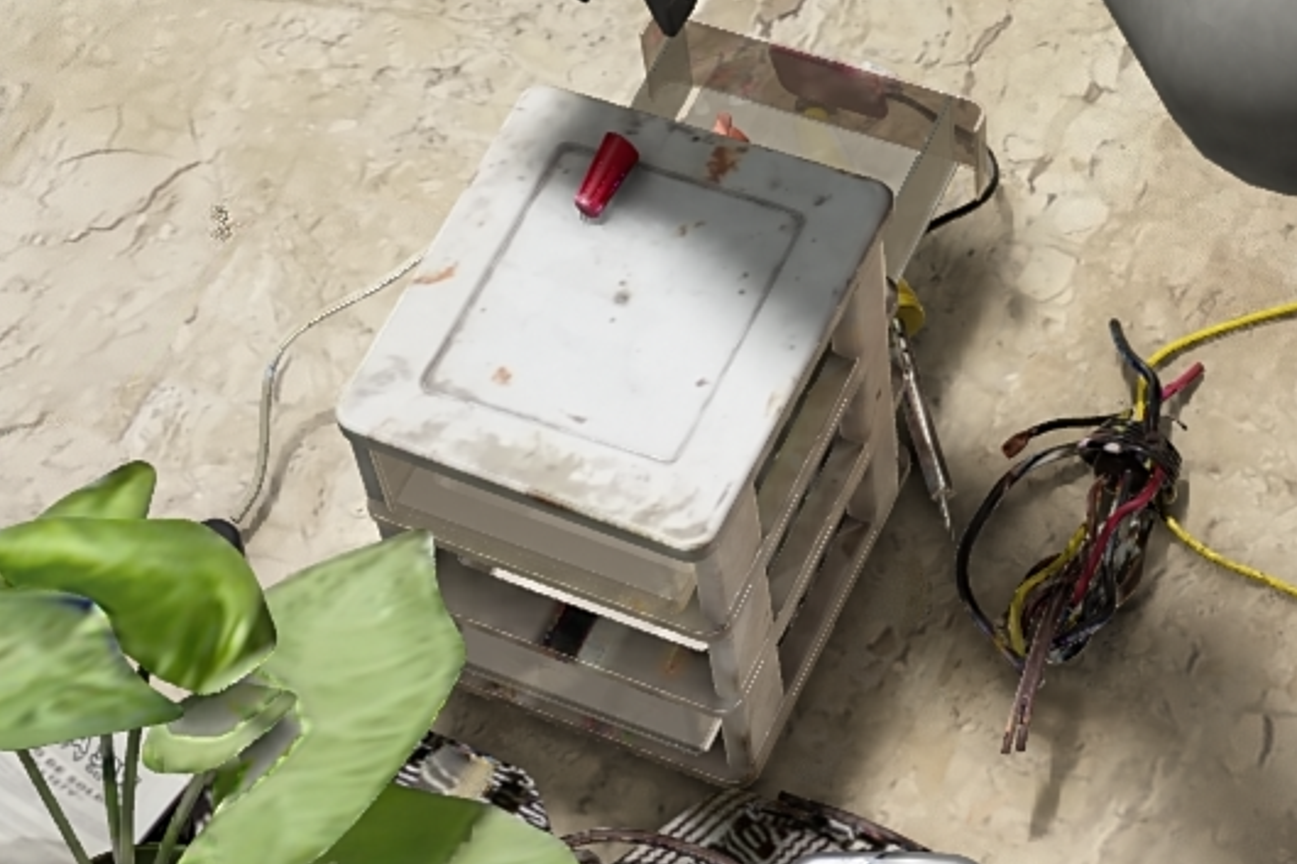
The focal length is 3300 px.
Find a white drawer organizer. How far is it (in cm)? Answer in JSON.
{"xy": [686, 549], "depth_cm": 95.0}
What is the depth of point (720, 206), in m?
1.014
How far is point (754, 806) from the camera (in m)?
1.061
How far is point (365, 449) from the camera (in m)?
1.005
